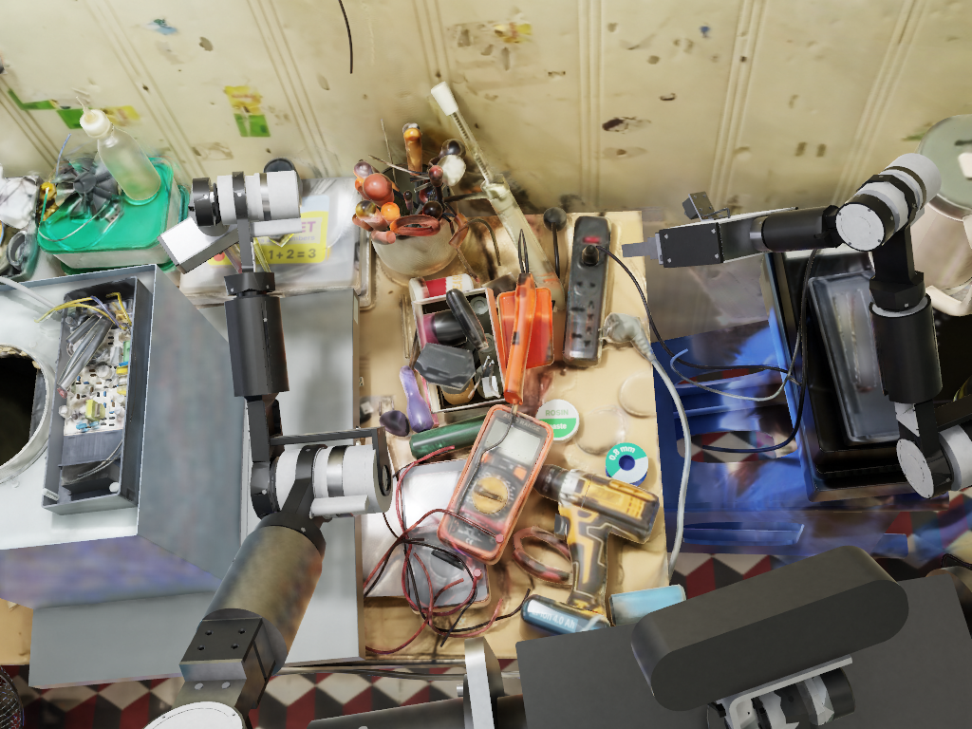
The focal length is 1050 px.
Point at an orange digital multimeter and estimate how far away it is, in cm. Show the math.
Pixel: (494, 491)
Opposite edges: (463, 555), (527, 414)
Size in pixels = sqrt((527 - 463)^2 + (555 - 414)^2) = 155 px
Actual size: about 19.5 cm
Depth = focal length * actual size / size in pixels = 1050 * 19.5 / 155 = 132.1 cm
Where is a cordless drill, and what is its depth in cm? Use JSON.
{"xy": [582, 497], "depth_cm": 134.8}
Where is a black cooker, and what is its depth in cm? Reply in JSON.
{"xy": [871, 482], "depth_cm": 150.0}
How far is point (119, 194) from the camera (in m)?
1.50
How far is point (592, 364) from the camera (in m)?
1.47
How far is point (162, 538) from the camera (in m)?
1.14
